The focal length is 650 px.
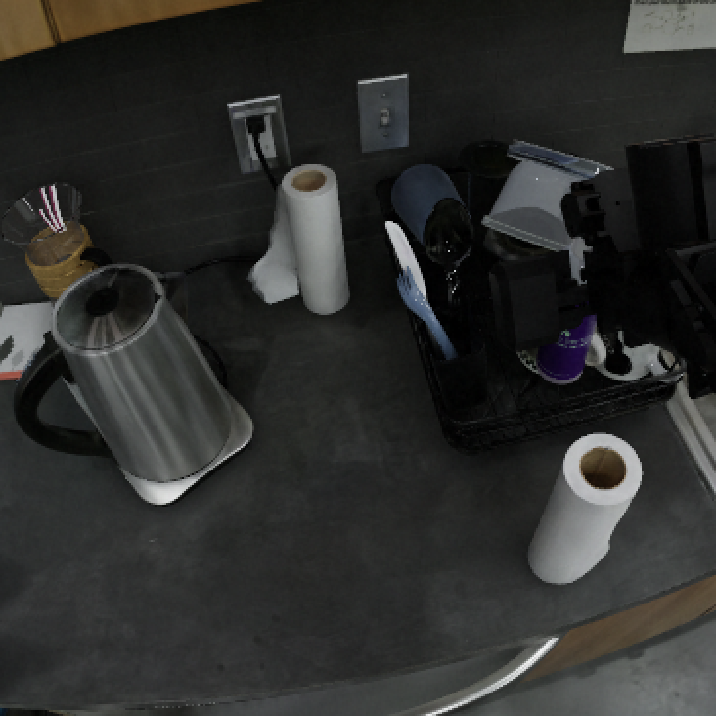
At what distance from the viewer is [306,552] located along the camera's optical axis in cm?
67.8

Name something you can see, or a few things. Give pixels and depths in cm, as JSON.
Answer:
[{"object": "silver electric kettle", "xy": [149, 357], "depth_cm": 58.4}]

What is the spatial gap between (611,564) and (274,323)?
1.720 ft

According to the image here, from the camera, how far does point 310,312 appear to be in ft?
2.897

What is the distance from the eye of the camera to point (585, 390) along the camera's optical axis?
0.747m

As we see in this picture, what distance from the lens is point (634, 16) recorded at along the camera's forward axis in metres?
0.727

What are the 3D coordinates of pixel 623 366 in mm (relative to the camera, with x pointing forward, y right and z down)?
(697, 301, 16)

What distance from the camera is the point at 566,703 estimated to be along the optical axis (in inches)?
50.22

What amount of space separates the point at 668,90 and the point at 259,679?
3.107 ft

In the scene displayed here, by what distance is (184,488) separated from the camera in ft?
2.350

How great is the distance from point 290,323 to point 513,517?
0.391 metres

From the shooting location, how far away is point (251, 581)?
66.1cm

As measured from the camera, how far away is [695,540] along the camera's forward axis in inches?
24.99

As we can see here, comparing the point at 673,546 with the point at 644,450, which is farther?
the point at 644,450

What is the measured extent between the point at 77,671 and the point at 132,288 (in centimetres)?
41.6

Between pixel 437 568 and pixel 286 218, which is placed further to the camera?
pixel 286 218

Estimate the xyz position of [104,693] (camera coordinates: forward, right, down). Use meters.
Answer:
(0.587, -0.263, 0.359)
